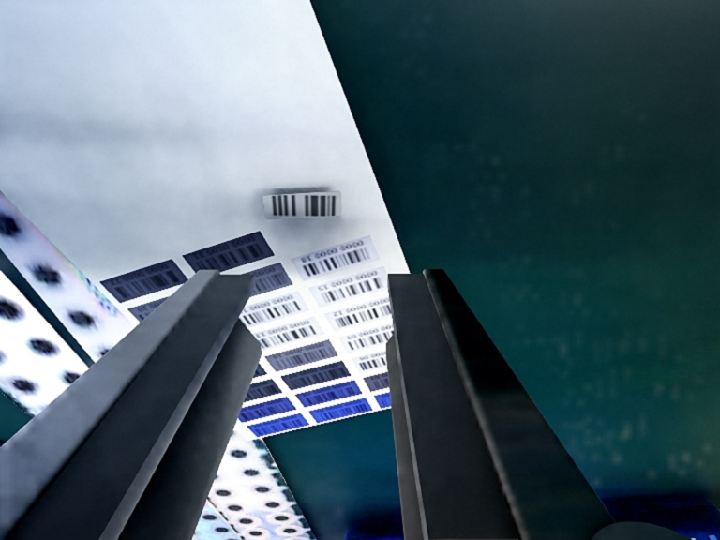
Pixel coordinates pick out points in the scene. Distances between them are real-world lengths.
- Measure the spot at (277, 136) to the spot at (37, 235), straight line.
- 6.7 cm
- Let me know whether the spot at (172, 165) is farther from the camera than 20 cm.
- no
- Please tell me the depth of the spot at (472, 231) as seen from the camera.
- 11.8 cm
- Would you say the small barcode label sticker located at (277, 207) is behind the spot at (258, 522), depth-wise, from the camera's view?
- no
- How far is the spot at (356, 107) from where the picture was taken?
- 9.6 cm
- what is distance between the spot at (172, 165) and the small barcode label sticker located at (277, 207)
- 2.5 cm
